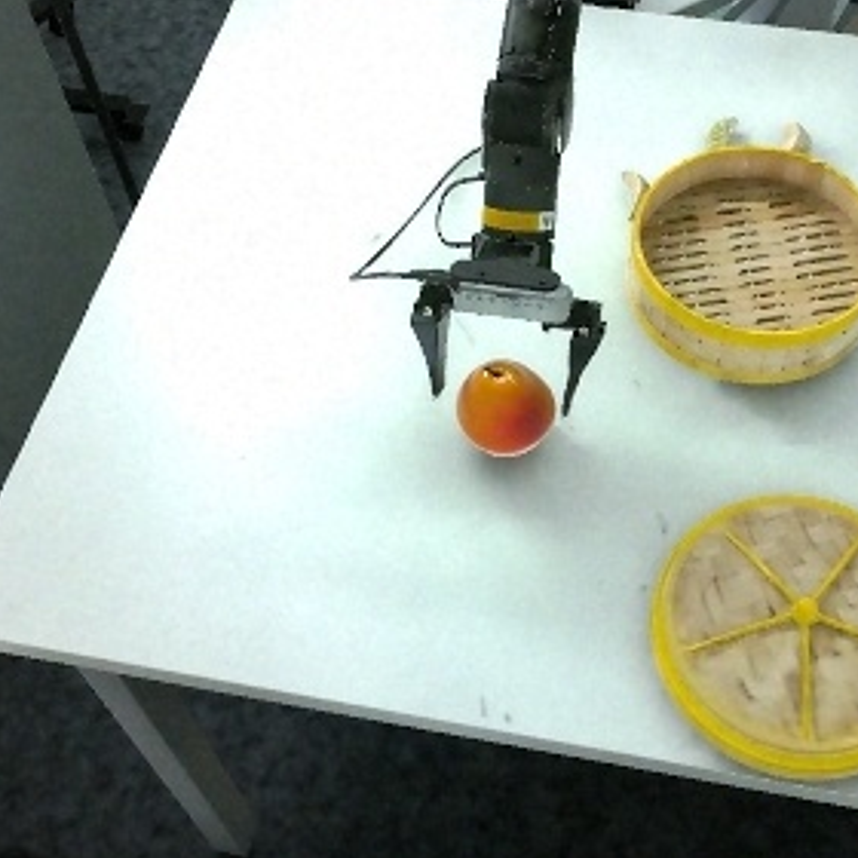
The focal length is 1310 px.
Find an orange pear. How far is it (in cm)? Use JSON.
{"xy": [491, 418], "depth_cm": 102.7}
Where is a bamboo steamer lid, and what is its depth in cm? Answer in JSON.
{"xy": [773, 663], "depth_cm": 94.3}
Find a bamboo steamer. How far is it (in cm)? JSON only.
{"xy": [730, 329], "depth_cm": 106.9}
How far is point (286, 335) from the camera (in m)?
1.156
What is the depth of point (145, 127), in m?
2.366
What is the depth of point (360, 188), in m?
1.256
